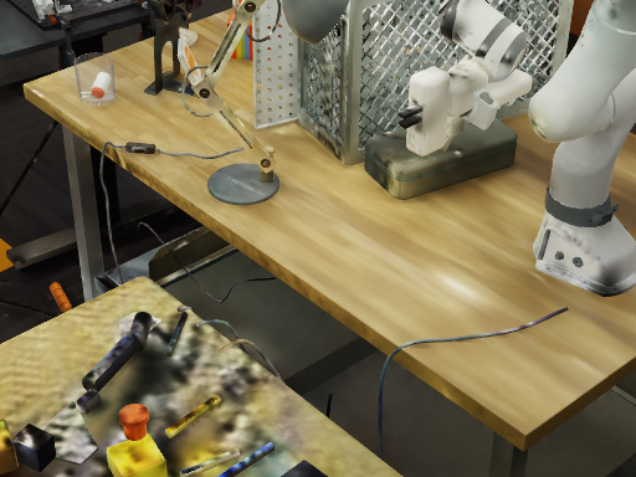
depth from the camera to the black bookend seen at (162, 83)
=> 9.6 feet
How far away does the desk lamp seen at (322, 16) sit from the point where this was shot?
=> 7.5 feet
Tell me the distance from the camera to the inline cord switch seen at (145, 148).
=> 8.8 feet
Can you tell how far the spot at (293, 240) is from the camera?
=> 8.0 feet
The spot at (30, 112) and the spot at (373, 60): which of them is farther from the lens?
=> The spot at (30, 112)
